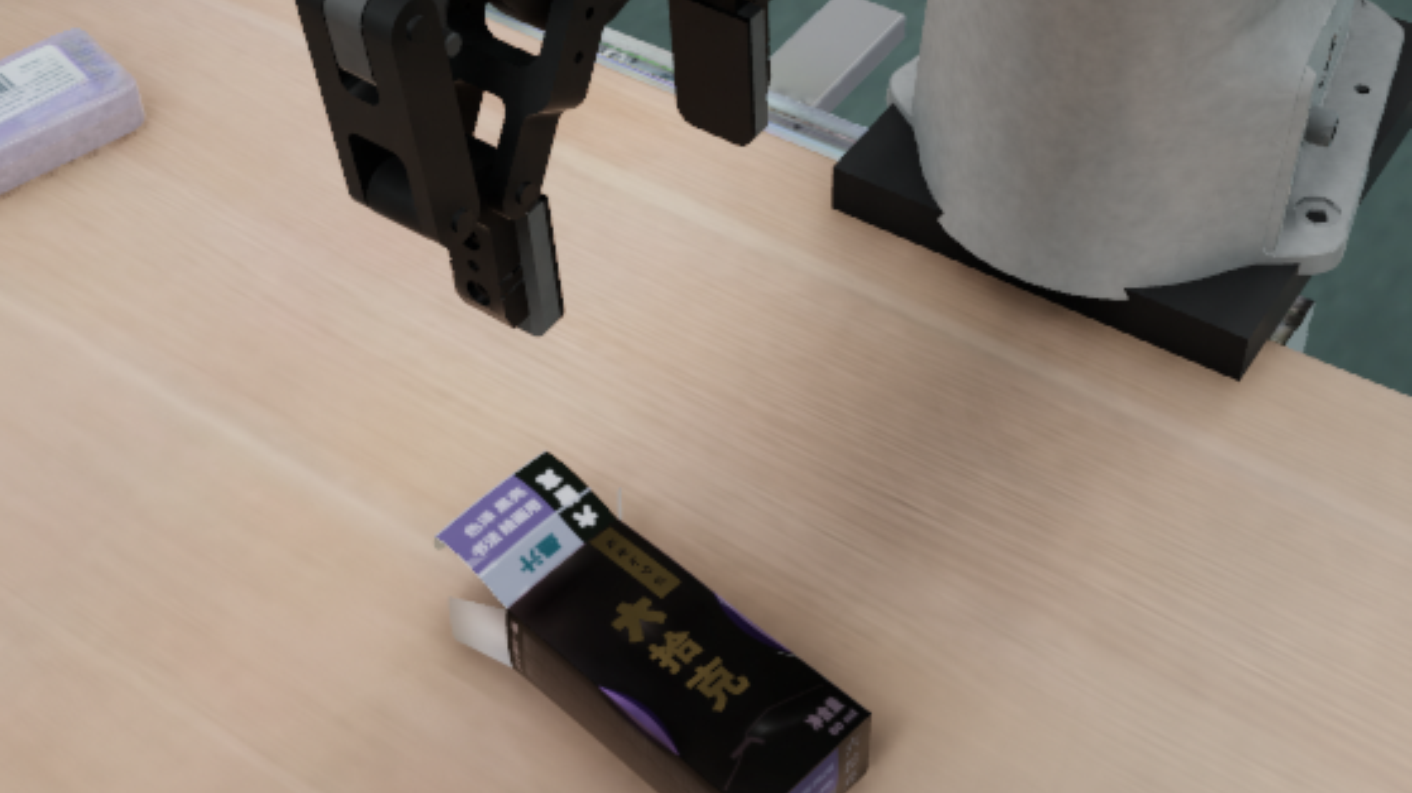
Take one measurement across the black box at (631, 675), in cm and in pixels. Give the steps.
Real span ≈ 5.9 cm
Edges: (583, 729), (710, 588)
Span in pixels = √((710 − 583)² + (729 − 588)²) = 190 px
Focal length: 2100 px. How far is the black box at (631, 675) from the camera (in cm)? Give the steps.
Distance = focal length × real span / span in pixels = 2100 × 5.9 / 190 = 65.2 cm
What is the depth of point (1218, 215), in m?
0.75
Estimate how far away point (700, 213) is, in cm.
83.2
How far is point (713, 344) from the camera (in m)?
0.78
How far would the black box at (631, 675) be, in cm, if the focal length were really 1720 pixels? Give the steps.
Distance = focal length × real span / span in pixels = 1720 × 5.9 / 190 = 53.4 cm
